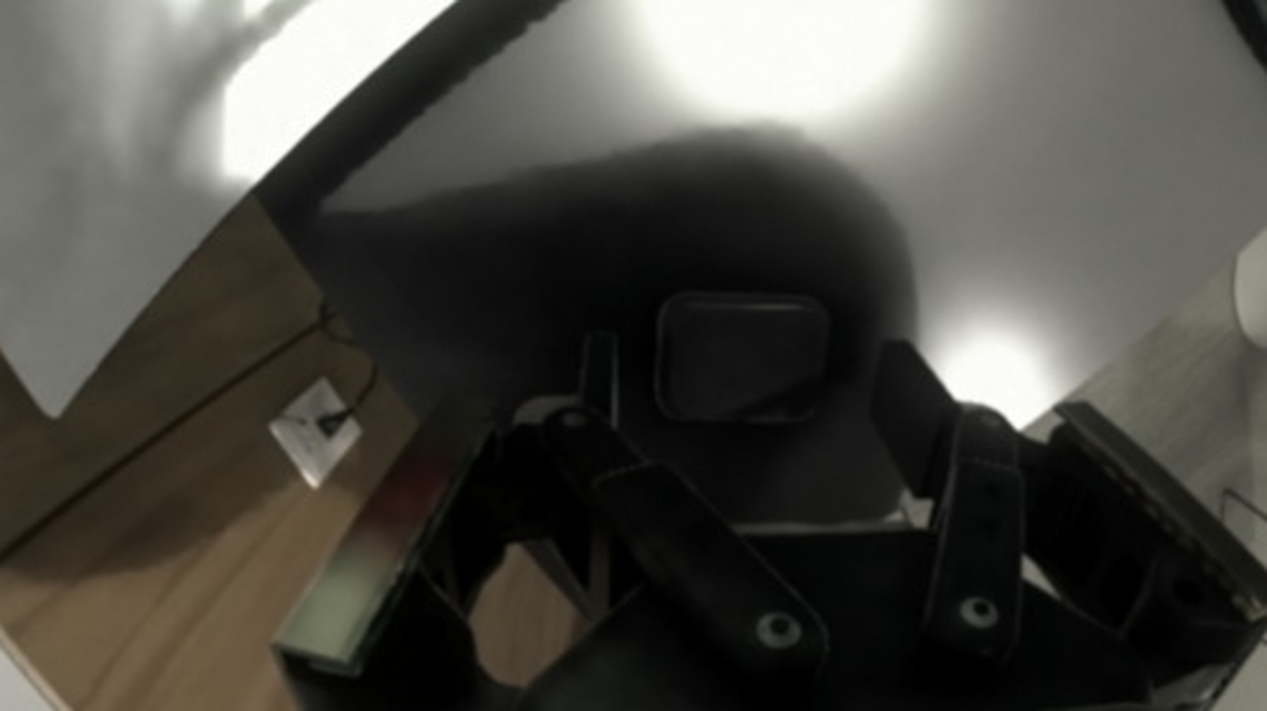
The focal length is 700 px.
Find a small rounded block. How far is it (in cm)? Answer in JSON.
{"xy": [715, 352], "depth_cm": 16.6}
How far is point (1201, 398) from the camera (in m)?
1.145
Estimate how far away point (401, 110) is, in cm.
16.0
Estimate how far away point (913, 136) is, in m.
0.156
